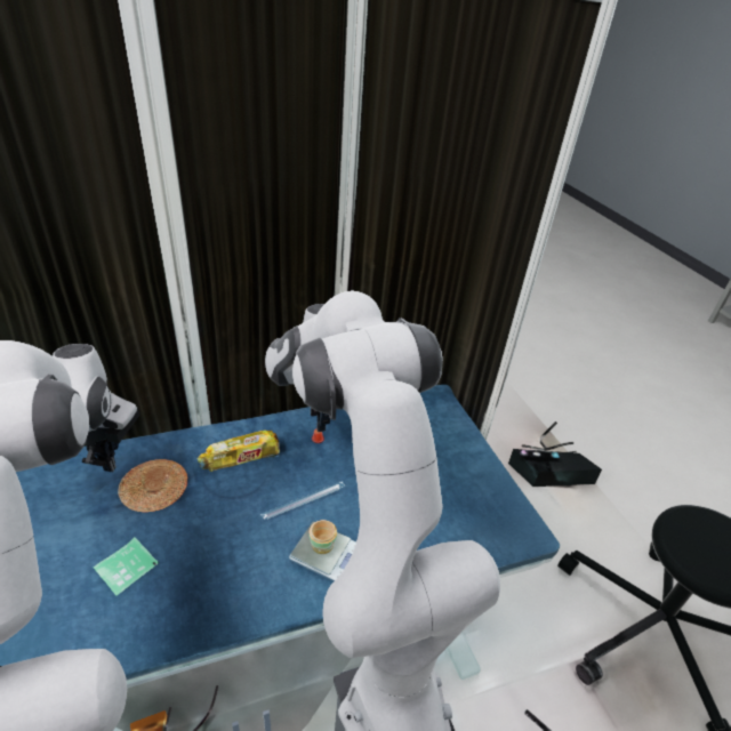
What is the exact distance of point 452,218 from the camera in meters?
1.413

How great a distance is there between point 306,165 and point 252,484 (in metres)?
0.783

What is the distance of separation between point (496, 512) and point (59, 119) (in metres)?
1.231

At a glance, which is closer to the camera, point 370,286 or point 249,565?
point 249,565

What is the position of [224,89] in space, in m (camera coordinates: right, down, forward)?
(-0.288, -0.563, 1.129)

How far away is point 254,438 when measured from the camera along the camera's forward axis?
138.9 centimetres

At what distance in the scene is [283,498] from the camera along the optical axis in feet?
4.285

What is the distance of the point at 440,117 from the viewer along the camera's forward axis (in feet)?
4.195

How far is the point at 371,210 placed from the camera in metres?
1.454

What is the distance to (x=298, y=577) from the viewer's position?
115.1cm

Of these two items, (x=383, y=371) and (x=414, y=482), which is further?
(x=383, y=371)

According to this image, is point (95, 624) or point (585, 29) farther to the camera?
point (585, 29)

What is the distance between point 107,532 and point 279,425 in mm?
484

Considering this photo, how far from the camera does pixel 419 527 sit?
70.2 cm

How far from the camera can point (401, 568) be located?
2.289 feet

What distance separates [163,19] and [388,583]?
1.029 m

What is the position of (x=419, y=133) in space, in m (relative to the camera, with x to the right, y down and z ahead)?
(0.129, -0.551, 1.311)
